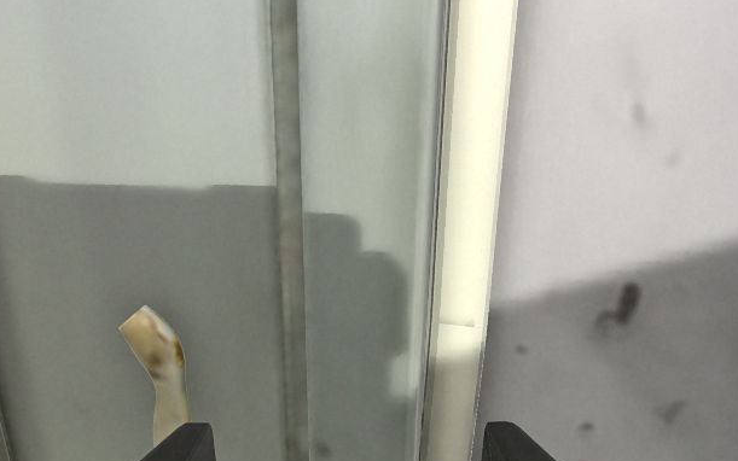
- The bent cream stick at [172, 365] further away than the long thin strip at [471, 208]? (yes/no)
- yes
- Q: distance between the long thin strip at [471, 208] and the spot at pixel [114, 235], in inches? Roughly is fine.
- about 3 inches
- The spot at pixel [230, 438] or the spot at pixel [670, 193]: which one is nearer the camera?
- the spot at pixel [670, 193]
